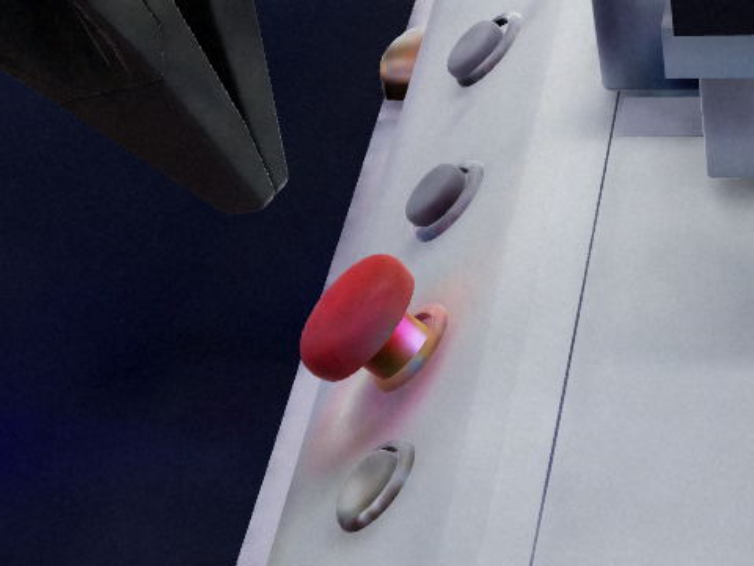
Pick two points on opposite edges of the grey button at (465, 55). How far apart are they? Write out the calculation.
Actual span ≈ 1.5 cm
Endpoints: (449, 72), (496, 25)
Span in the image = √((496 - 449)² + (72 - 25)²) = 66 px
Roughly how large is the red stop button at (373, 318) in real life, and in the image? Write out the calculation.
Actual span ≈ 2.7 cm
Endpoints: (316, 377), (414, 278)
Span in the image = √((414 - 316)² + (377 - 278)²) = 139 px
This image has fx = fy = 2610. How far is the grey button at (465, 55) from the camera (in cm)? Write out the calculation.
Depth = focal length × actual span / span in the image = 2610 × 1.5 / 66 = 59.3 cm
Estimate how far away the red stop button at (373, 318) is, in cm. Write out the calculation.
Depth = focal length × actual span / span in the image = 2610 × 2.7 / 139 = 50.7 cm
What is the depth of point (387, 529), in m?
0.47
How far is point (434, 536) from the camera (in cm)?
45.0
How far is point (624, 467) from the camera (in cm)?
44.8
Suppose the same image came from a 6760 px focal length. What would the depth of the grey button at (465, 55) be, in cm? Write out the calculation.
Depth = focal length × actual span / span in the image = 6760 × 1.5 / 66 = 153.6 cm
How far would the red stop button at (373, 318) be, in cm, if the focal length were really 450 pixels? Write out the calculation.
Depth = focal length × actual span / span in the image = 450 × 2.7 / 139 = 8.7 cm
